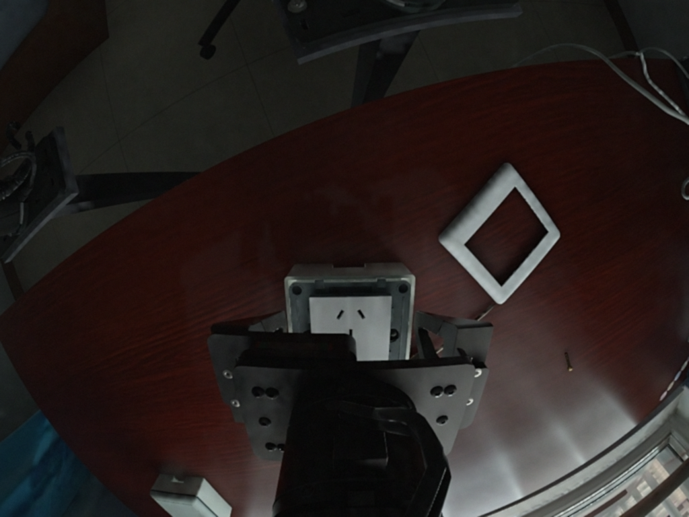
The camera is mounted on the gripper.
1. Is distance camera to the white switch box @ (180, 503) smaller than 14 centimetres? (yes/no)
no
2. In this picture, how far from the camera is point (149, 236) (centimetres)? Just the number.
22.6
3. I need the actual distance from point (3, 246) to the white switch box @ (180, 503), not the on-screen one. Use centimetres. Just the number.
41.1
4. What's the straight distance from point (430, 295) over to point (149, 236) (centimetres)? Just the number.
24.6
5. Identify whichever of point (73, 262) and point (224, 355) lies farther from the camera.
point (73, 262)
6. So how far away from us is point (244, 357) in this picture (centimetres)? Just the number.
11.9
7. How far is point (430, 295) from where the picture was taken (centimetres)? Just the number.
24.2
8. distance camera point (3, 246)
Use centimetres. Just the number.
21.2
